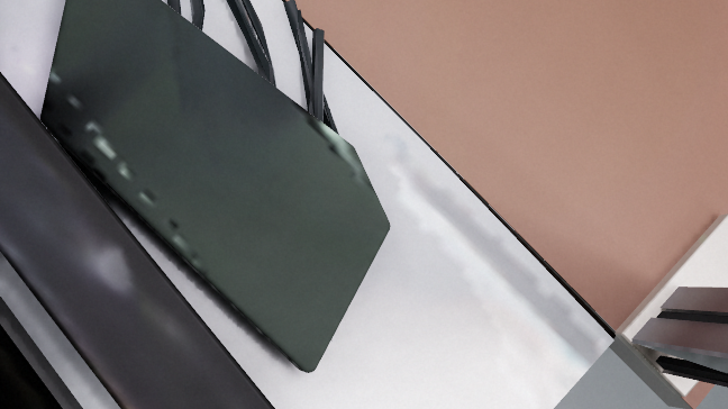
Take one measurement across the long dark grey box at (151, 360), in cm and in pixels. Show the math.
Physical size ~ 5.1 cm
Opposite edges: (109, 393), (203, 321)
Apparent size = sqrt((203 - 109)**2 + (393 - 321)**2) = 118 px
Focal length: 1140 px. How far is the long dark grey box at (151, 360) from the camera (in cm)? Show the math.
Distance = focal length * physical size / apparent size = 1140 * 5.1 / 118 = 49.3 cm
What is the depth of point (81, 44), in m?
0.512
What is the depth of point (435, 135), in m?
0.575
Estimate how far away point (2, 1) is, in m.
0.539
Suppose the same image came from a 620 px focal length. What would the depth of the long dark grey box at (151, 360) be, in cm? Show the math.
Distance = focal length * physical size / apparent size = 620 * 5.1 / 118 = 26.8 cm
